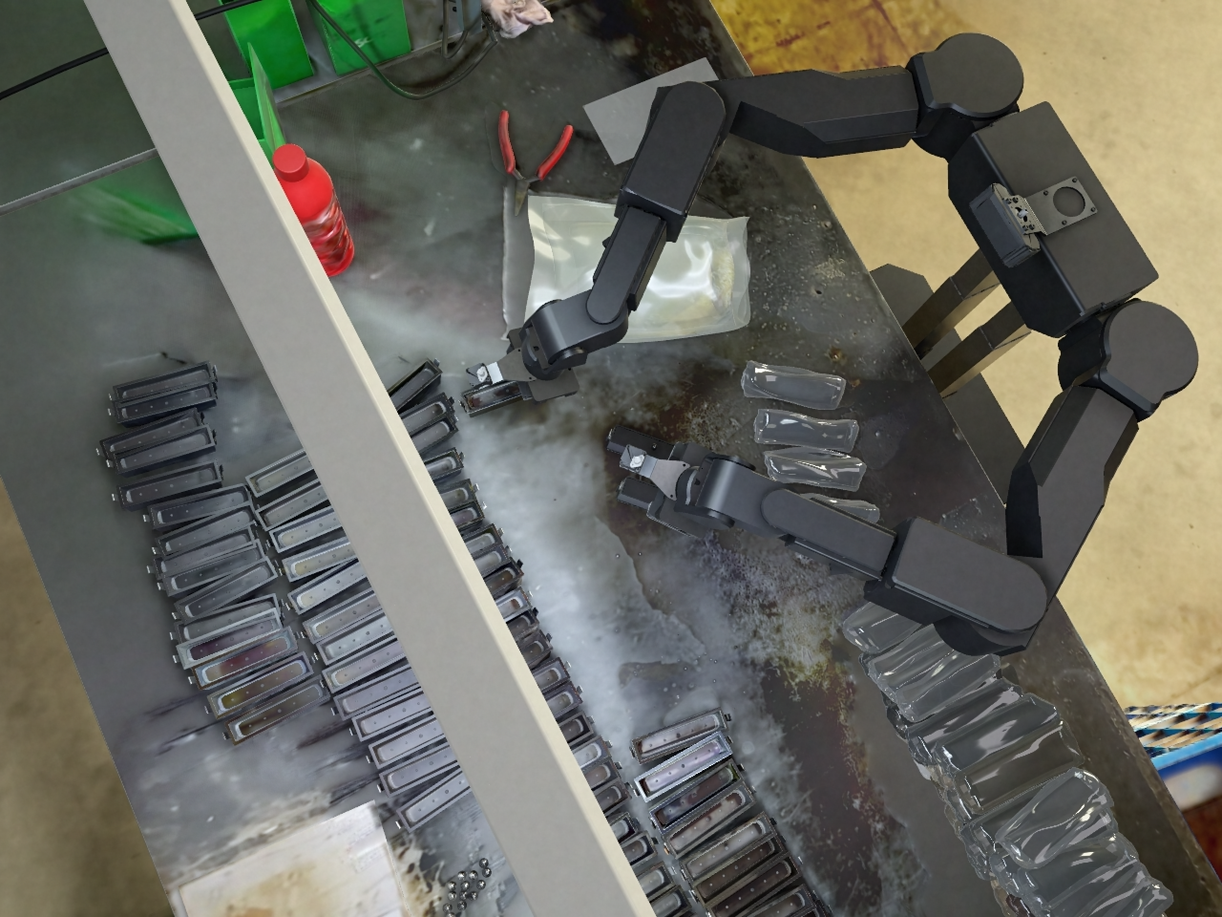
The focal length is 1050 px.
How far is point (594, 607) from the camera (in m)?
1.417
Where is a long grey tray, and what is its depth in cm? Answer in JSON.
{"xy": [282, 542], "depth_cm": 137.0}
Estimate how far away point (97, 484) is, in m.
1.404
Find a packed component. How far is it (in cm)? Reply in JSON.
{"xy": [824, 389], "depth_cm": 148.4}
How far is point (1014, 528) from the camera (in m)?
1.225
